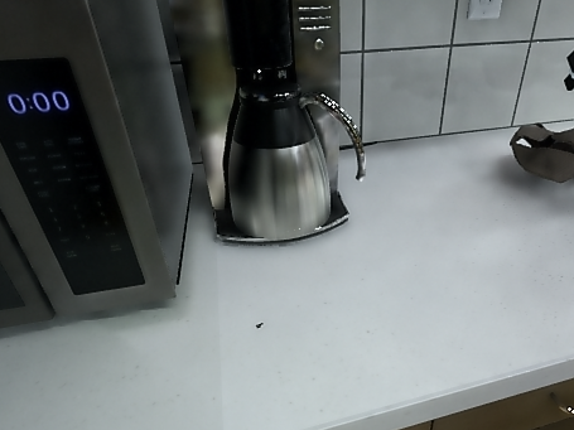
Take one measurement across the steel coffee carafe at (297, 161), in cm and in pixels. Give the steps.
Real span ~ 21.1 cm
Endpoints: (297, 83), (297, 237)
Span in the image = 237 - 83 = 154 px
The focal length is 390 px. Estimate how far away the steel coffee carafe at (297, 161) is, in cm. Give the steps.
Depth = focal length * real span / span in the image = 390 * 21.1 / 154 = 53.4 cm
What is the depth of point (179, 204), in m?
0.571
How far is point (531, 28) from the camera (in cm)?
88.0
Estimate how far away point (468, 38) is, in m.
0.853
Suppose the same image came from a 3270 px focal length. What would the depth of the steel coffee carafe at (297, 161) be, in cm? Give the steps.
Depth = focal length * real span / span in the image = 3270 * 21.1 / 154 = 448.0 cm
